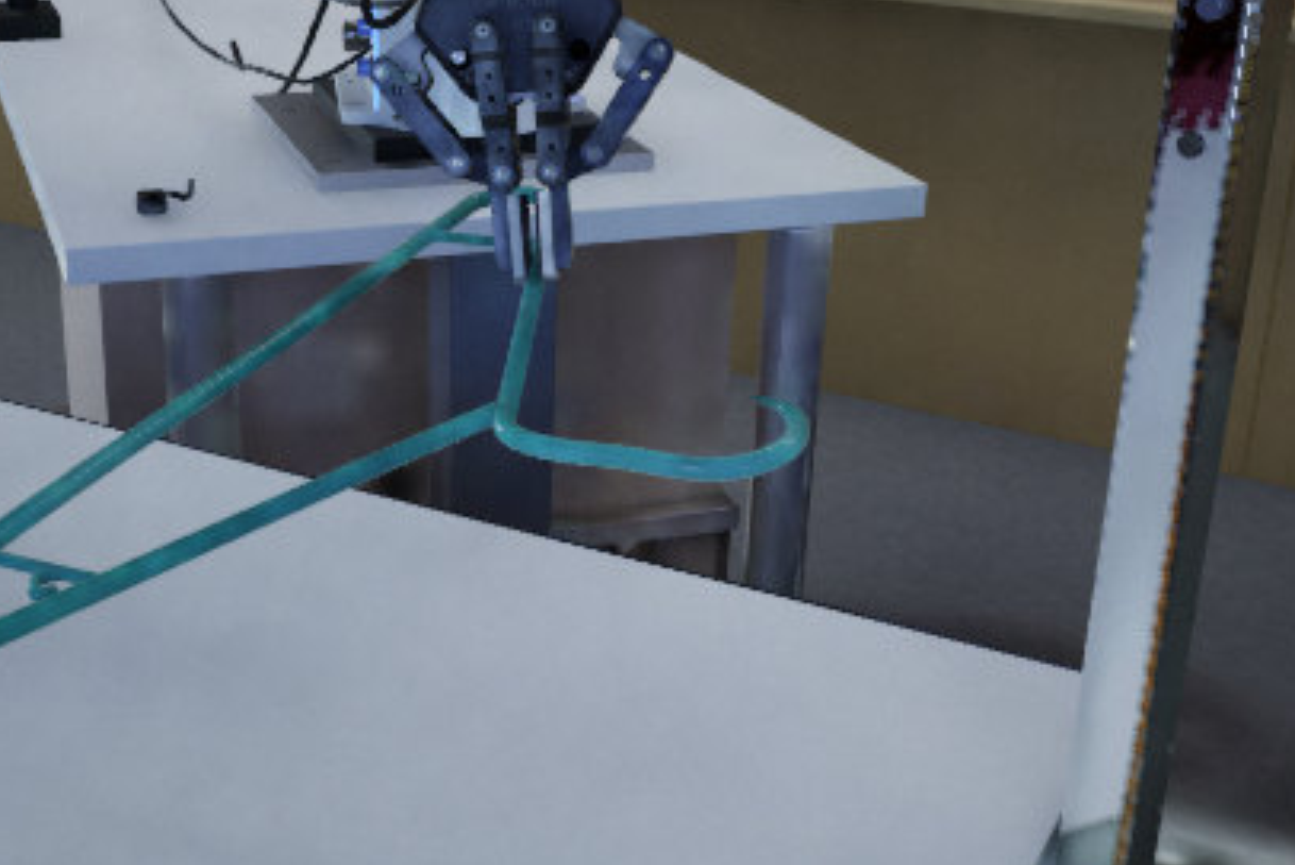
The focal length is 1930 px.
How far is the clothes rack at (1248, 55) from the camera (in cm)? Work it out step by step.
True size ≈ 3.1 cm
Edges: (1119, 413), (1224, 428)
Size in pixels = sqrt((1224 - 1119)^2 + (428 - 413)^2) = 106 px
Depth = focal length * true size / size in pixels = 1930 * 3.1 / 106 = 56.4 cm
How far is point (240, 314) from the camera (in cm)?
153.3
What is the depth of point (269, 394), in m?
1.57
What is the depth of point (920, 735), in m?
0.71
